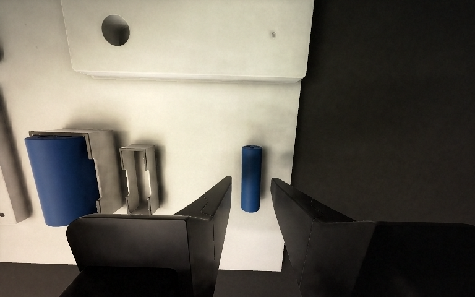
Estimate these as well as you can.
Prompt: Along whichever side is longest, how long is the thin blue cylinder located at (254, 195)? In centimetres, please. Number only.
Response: 5.1

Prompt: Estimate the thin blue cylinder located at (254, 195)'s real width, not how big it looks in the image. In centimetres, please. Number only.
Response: 1.5

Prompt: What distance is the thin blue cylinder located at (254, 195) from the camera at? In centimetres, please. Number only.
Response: 11.5

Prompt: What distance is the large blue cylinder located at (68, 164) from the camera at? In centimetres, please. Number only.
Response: 9.8

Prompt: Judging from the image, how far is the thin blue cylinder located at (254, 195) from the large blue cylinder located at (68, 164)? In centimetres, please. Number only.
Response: 12.2

